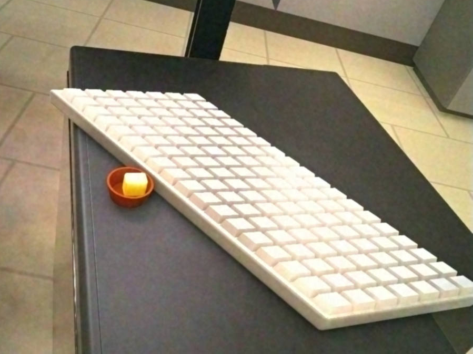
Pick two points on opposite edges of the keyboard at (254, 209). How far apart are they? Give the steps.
Actual size ≈ 38.1 cm
Opposite edges: (77, 88), (410, 316)
Size in pixels = sqrt((410 - 77)^2 + (316 - 88)^2) = 404 px
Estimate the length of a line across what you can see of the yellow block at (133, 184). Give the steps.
Actual size ≈ 2.3 cm
Opposite edges: (122, 184), (147, 184)
Size in pixels = 147 - 122 = 25 px
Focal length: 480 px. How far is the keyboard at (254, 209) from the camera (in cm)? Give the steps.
Depth = focal length * actual size / size in pixels = 480 * 38.1 / 404 = 45.3 cm
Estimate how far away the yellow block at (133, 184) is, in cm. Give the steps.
Depth = focal length * actual size / size in pixels = 480 * 2.3 / 25 = 44.2 cm
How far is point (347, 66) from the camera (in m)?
2.116
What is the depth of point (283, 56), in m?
2.035
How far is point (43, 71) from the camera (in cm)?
151.6
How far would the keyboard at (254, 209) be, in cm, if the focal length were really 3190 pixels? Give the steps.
Depth = focal length * actual size / size in pixels = 3190 * 38.1 / 404 = 300.8 cm
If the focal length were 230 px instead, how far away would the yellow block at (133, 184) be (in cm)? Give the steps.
Depth = focal length * actual size / size in pixels = 230 * 2.3 / 25 = 21.2 cm
